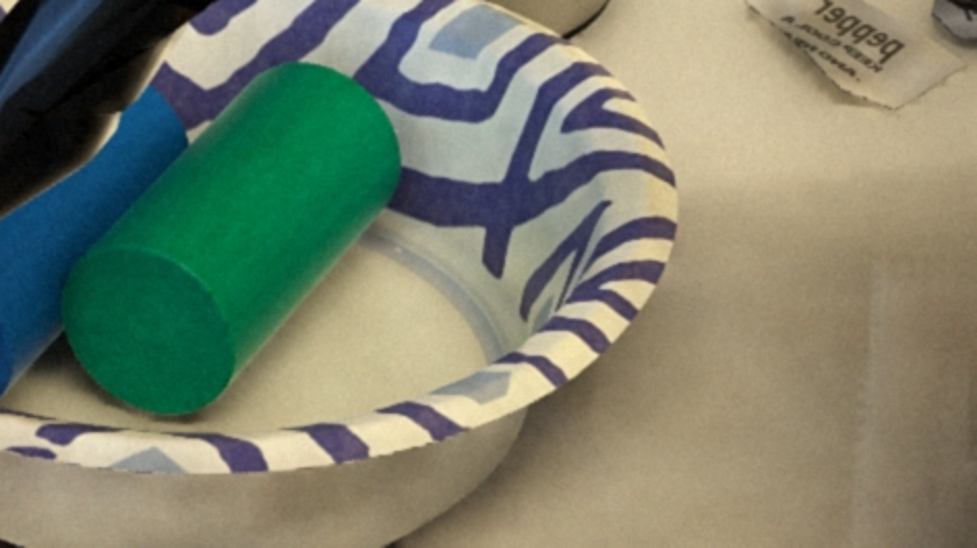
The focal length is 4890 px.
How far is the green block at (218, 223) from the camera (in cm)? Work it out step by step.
Real size ≈ 2.9 cm
Opposite edges: (164, 171), (302, 303)
Size in the image = √((302 − 164)² + (303 − 171)²) = 191 px
Depth = focal length × real size ÷ size in the image = 4890 × 2.9 ÷ 191 = 74.2 cm
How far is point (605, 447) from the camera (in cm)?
73.4
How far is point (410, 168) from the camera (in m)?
0.776
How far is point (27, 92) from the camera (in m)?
0.307
